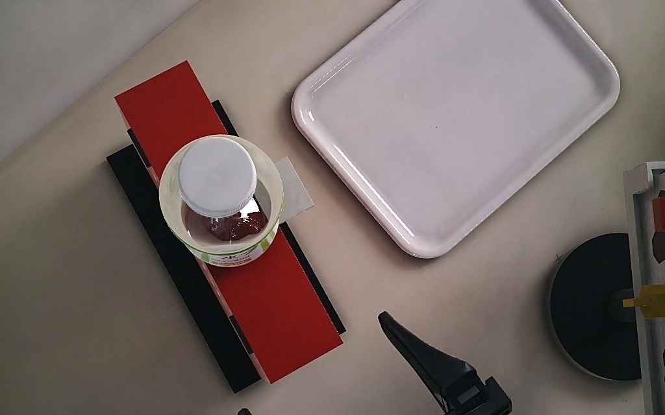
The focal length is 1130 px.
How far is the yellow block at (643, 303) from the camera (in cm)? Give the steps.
True size ≈ 2.4 cm
Edges: (643, 286), (643, 317)
Size in pixels = 317 − 286 = 31 px
Distance from the camera = focal length × true size ÷ size in pixels = 1130 × 2.4 ÷ 31 = 87.5 cm
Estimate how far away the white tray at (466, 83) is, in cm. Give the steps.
True size ≈ 26.1 cm
Edges: (349, 188), (562, 4)
Size in pixels = √((562 − 349)² + (188 − 4)²) = 281 px
Distance from the camera = focal length × true size ÷ size in pixels = 1130 × 26.1 ÷ 281 = 105.0 cm
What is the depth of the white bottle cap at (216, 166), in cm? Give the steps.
True size ≈ 4.1 cm
Edges: (216, 136), (216, 217)
Size in pixels = 217 − 136 = 81 px
Distance from the camera = focal length × true size ÷ size in pixels = 1130 × 4.1 ÷ 81 = 57.2 cm
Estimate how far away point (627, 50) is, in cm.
104.3
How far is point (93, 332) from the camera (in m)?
0.962
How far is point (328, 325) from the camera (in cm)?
78.9
